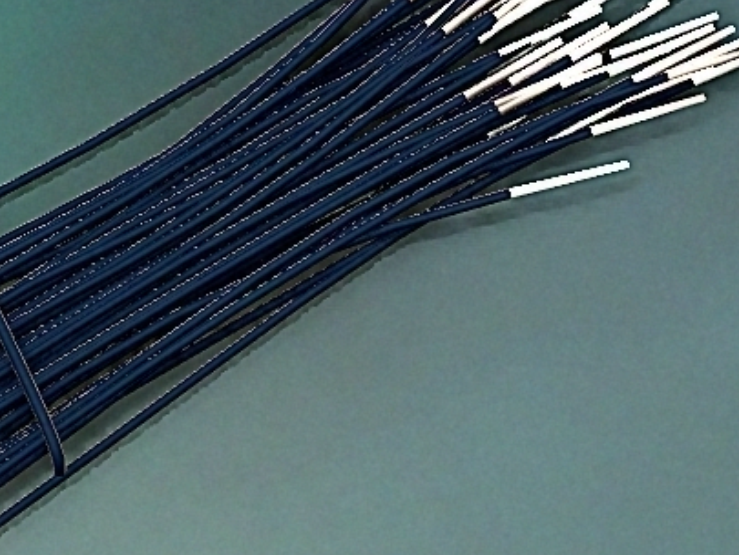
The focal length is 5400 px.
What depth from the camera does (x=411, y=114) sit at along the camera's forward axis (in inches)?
22.89

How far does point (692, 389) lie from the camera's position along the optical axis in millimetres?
571

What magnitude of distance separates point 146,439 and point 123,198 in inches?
1.05

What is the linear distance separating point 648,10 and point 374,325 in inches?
1.82

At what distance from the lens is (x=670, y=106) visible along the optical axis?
58.1 centimetres

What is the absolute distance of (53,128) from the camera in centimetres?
58.4

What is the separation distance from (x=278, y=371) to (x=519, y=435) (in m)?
0.027

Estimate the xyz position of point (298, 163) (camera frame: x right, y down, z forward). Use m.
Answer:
(-0.008, -0.012, 0.579)

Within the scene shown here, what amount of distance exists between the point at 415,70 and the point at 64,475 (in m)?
0.059

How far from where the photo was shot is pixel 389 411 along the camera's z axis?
570 millimetres

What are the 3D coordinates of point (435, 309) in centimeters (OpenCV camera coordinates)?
(0.7, 0.3, 57.5)

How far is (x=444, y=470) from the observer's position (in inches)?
22.32

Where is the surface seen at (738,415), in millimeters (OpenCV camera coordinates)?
(39, 15, 569)

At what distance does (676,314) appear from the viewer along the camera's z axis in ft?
1.884

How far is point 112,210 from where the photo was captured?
576mm

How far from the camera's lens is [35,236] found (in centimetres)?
57.4

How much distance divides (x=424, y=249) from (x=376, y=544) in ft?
0.113
